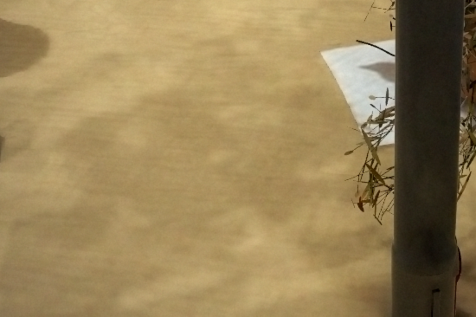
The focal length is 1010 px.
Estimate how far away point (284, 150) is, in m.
0.704
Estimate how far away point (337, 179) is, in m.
0.671
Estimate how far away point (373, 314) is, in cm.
56.2
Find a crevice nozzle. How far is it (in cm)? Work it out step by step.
Location: (430, 227)
Edge pixels: (394, 108), (460, 109)
Apparent span = √((460 - 394)² + (109 - 108)²) = 66 px
Actual span ≈ 3.1 cm
Distance = focal length × actual span / apparent span = 1010 × 3.1 / 66 = 47.4 cm
